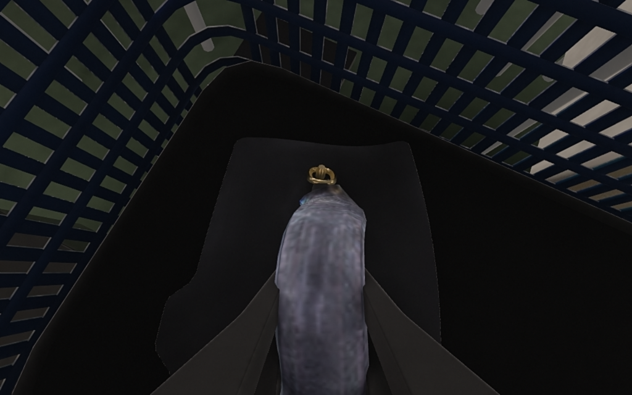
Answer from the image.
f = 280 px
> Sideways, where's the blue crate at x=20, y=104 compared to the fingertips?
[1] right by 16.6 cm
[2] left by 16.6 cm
[2]
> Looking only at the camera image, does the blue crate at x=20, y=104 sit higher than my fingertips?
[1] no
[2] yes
[2]
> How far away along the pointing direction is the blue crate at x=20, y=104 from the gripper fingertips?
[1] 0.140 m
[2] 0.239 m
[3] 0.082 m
[3]
